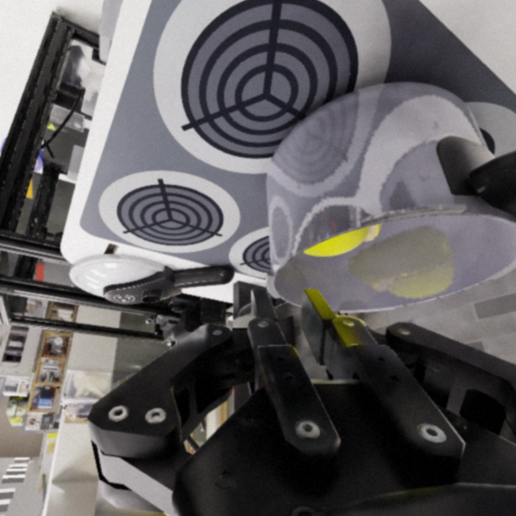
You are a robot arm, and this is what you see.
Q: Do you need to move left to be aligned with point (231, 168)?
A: Yes.
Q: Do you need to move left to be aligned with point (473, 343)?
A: No.
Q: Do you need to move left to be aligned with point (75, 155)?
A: Yes.
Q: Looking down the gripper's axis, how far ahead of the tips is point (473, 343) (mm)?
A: Depth-wise, along the approach, point (473, 343) lies in front of the fingers by 63 millimetres.
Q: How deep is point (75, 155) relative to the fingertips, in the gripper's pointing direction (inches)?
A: The approach-axis offset between the TCP and point (75, 155) is 6.2 inches.
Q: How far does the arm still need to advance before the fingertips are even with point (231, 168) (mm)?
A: The remaining forward travel before the fingers are even with point (231, 168) is 81 millimetres.
